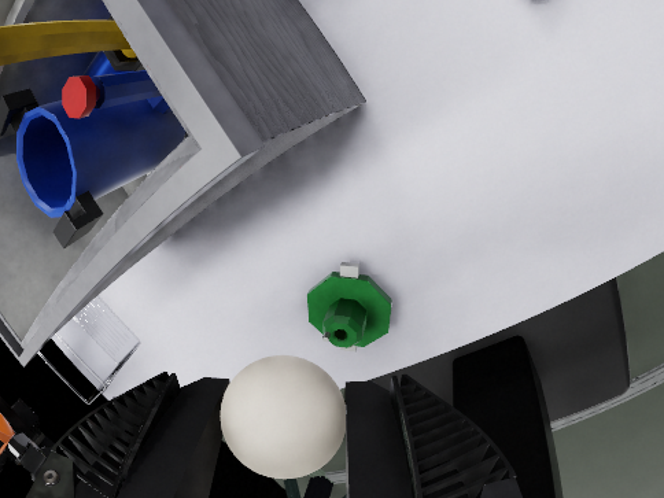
- the green flanged fitting forward distance from tips along the approach axis: 104 mm
- the green flanged fitting lateral position vs fingertips: right: 29 mm
